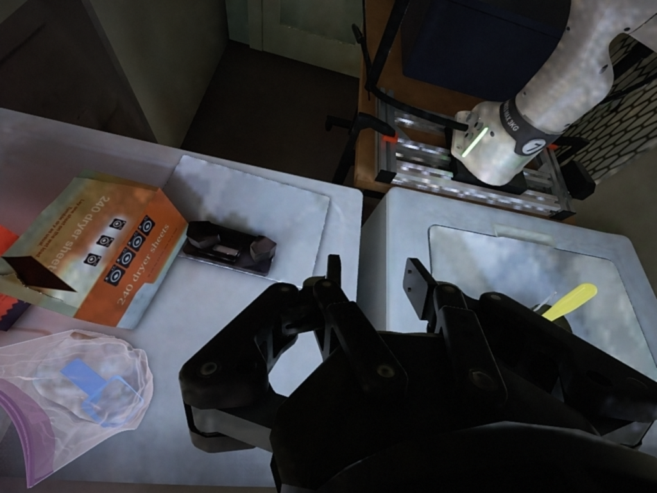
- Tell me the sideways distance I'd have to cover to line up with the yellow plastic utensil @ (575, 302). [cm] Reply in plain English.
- With respect to the gripper tips, the lateral displacement of the yellow plastic utensil @ (575, 302) is 34.9 cm right.
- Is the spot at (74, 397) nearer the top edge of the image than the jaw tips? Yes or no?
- No.
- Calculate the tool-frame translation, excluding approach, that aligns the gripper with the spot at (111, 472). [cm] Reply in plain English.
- The in-plane displacement from the gripper axis to the spot at (111, 472) amounts to 28.7 cm left and 29.4 cm down.
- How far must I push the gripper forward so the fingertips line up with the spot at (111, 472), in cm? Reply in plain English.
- The along-axis distance from the fingertips to the spot at (111, 472) works out to 5.0 cm.
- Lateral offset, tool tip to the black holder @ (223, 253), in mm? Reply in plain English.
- Lining my fingers up with the black holder @ (223, 253) takes a sideways move of 196 mm left.
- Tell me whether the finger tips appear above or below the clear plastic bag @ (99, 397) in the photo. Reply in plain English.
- The finger tips appear above the clear plastic bag @ (99, 397) in the photo.
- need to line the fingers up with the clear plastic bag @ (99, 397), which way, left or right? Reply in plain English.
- To center on the clear plastic bag @ (99, 397), the arm must translate left.
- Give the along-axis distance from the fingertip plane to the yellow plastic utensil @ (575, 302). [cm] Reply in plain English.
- The fingertips would come level with the yellow plastic utensil @ (575, 302) after a forward move of 19.3 cm.
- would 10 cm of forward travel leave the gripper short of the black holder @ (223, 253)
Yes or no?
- yes
